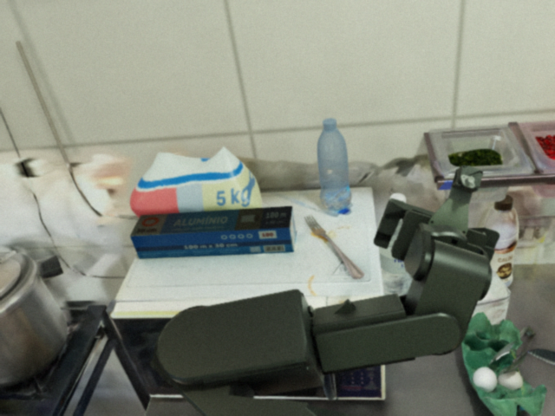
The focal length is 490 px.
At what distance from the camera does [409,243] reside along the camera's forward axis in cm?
60.9

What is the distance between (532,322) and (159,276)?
33.15 inches

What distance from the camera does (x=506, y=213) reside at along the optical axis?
109.4 cm

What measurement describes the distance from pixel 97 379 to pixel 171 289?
28.39 inches

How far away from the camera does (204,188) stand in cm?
102.6

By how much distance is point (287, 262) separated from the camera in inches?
37.51

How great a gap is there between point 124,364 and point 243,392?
1.227 metres

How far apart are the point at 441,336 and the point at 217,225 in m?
0.564

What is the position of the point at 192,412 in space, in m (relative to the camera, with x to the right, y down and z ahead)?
(-0.183, 0.442, 1.050)

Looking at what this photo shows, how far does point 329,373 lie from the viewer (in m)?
0.526

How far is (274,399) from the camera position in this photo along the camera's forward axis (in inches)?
19.24

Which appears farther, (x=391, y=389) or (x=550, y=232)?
(x=550, y=232)

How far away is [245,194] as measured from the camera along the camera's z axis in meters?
1.026

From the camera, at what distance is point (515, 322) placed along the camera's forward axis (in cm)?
112.0

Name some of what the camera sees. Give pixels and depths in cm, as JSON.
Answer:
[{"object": "white egg", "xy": [480, 380], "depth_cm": 95.5}, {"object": "blue water bottle", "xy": [331, 162], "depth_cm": 98.6}]

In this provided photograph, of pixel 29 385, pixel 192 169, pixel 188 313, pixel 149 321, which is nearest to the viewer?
pixel 188 313

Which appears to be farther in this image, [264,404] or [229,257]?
[229,257]

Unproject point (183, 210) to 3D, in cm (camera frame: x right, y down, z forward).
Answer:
(-20.1, 0.5, 103.7)
